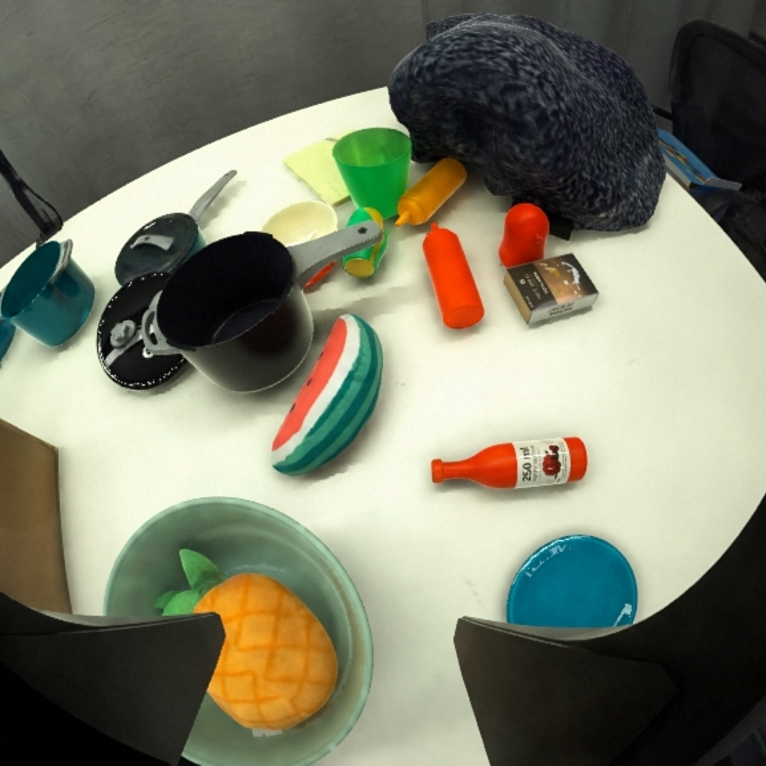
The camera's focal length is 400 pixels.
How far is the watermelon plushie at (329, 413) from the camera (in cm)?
29.4
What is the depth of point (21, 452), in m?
0.286
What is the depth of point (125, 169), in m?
0.716
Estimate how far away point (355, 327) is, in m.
0.299
